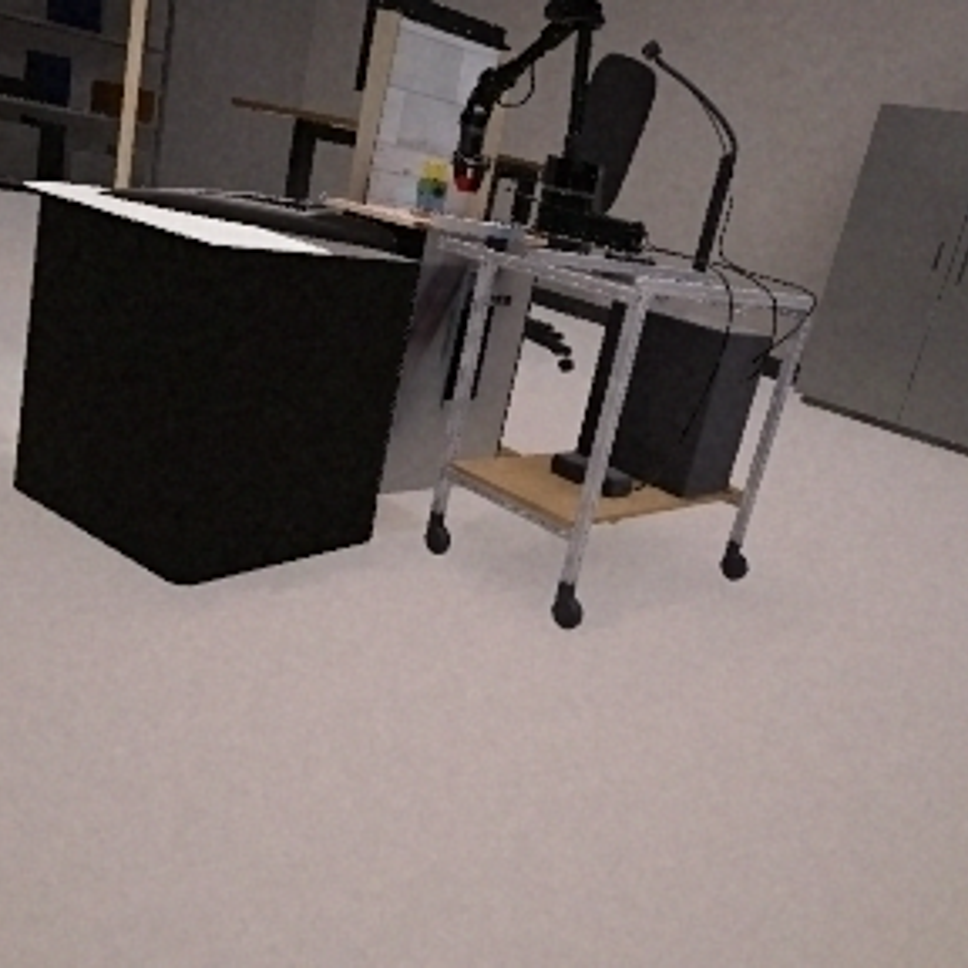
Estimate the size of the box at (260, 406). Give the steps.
Actual size ≈ 58.3 cm
Edges: (24, 366), (389, 429)
Size in pixels = sqrt((389 - 24)^2 + (429 - 366)^2) = 370 px
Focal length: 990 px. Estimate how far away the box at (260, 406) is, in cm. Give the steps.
Depth = focal length * actual size / size in pixels = 990 * 58.3 / 370 = 156.0 cm
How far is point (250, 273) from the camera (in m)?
1.331
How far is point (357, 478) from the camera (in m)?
1.654
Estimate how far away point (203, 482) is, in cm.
139.2
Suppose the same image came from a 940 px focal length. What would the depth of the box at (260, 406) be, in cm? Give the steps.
Depth = focal length * actual size / size in pixels = 940 * 58.3 / 370 = 148.1 cm
